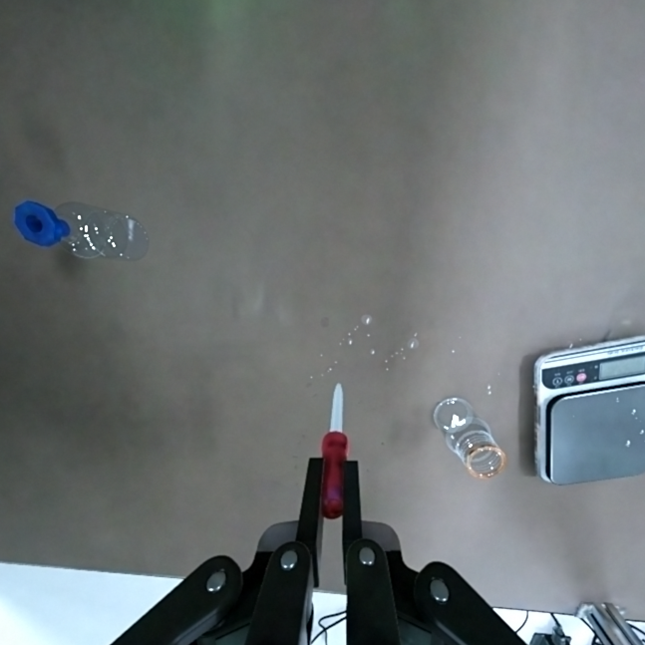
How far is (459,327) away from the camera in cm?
31.3

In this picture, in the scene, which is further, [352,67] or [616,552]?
[616,552]

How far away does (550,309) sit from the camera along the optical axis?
0.293m

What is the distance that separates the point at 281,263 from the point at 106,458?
1.447 ft

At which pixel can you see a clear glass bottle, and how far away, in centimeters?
(472,448), 24.2 centimeters

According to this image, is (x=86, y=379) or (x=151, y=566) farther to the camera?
(x=151, y=566)

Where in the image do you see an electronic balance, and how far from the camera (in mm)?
[615, 383], 276 mm

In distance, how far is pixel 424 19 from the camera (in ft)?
0.895

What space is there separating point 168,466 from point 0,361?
28.6 centimetres

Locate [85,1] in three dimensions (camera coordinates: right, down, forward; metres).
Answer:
(-0.233, -0.317, 0.319)

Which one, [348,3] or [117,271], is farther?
[117,271]

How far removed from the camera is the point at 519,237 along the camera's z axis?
0.287m

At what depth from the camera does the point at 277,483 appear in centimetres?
39.6

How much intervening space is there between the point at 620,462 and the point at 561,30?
506 millimetres

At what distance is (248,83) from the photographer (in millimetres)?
307

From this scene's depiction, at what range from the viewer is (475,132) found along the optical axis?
27.9 centimetres

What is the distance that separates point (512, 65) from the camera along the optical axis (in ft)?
0.871

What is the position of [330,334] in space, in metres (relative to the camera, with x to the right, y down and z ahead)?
(0.017, 0.024, 0.340)

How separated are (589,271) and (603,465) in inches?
10.38
